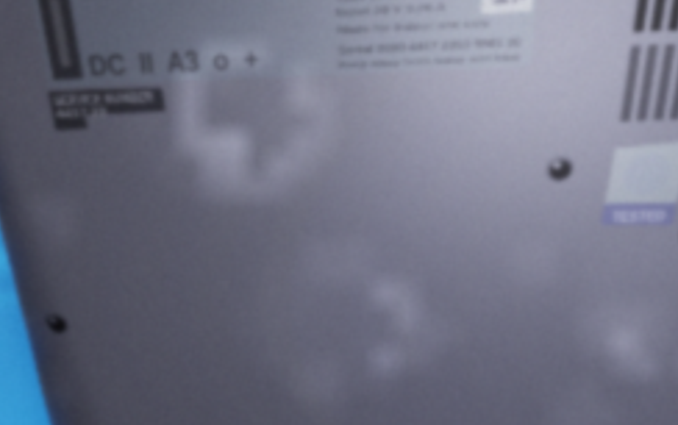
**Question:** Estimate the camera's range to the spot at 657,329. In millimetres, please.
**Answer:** about 235 mm

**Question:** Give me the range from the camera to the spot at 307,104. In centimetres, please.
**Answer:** about 20.5 cm

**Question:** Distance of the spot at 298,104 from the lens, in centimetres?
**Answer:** about 20.5 cm

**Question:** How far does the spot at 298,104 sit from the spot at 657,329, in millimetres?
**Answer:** about 117 mm

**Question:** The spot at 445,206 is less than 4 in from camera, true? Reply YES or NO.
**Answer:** NO

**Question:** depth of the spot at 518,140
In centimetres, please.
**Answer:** about 21.0 cm

